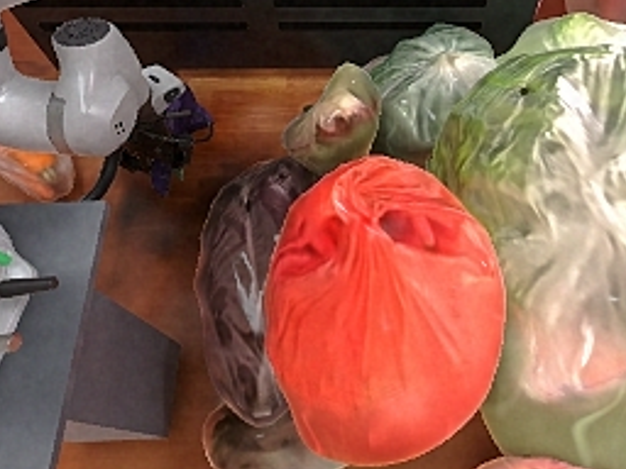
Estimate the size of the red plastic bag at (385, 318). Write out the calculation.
Actual size ≈ 33.0 cm
Endpoints: (385, 156), (385, 464)
Apparent size = 464 − 156 = 308 px
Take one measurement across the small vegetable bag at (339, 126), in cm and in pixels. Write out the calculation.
Actual size ≈ 15.6 cm
Endpoints: (305, 165), (376, 86)
Apparent size = √((376 − 305)² + (165 − 86)²) = 106 px
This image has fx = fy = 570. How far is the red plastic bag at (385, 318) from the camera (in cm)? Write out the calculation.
Distance = focal length × actual size / apparent size = 570 × 33.0 / 308 = 61.1 cm
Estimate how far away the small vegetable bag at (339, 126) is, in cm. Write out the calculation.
Distance = focal length × actual size / apparent size = 570 × 15.6 / 106 = 83.9 cm
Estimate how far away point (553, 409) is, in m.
0.61
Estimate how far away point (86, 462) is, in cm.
83.5
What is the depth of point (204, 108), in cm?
110.5
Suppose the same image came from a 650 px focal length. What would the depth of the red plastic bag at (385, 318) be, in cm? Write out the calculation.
Distance = focal length × actual size / apparent size = 650 × 33.0 / 308 = 69.6 cm
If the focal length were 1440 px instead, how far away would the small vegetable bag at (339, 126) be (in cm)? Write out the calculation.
Distance = focal length × actual size / apparent size = 1440 × 15.6 / 106 = 211.9 cm
